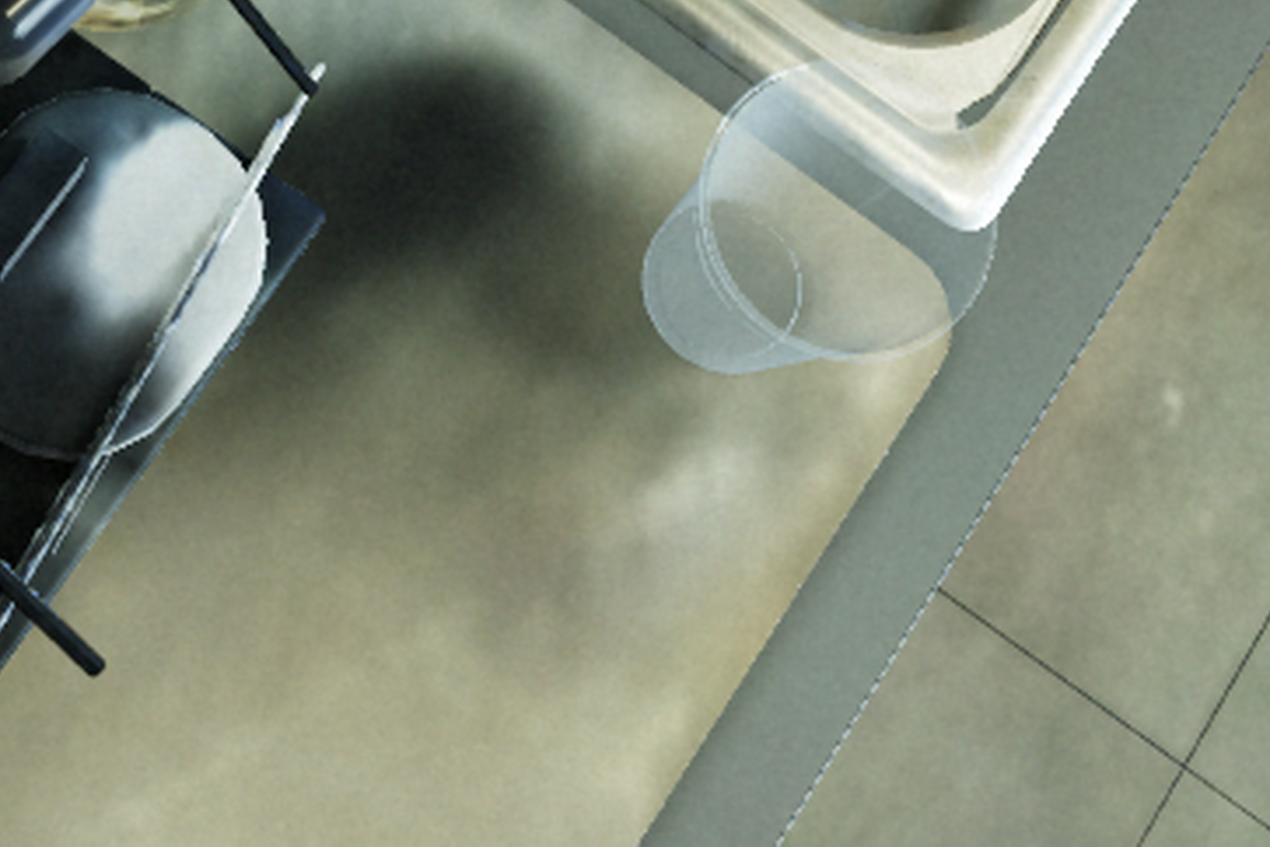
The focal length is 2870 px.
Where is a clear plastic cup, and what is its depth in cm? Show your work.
Location: (813, 152)
Edges: (804, 63), (829, 359)
Size in the image = sqrt((829 - 804)^2 + (359 - 63)^2) = 297 px
Real size: about 8.8 cm
Distance from the camera = focal length * real size / size in the image = 2870 * 8.8 / 297 = 85.0 cm
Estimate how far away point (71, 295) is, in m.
0.82
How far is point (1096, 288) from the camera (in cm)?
97.1
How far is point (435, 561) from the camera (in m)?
0.91
